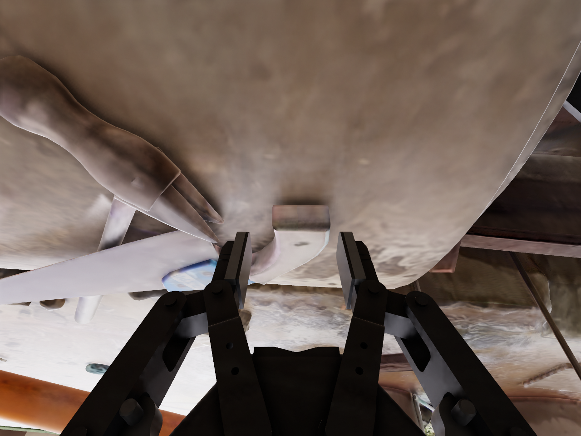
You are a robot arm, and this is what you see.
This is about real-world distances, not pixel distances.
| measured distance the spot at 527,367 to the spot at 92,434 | 120.3 cm |
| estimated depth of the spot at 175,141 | 16.1 cm |
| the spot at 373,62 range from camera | 13.5 cm |
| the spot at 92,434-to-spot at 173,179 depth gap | 7.0 cm |
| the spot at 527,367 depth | 88.8 cm |
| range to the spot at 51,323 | 87.9 cm |
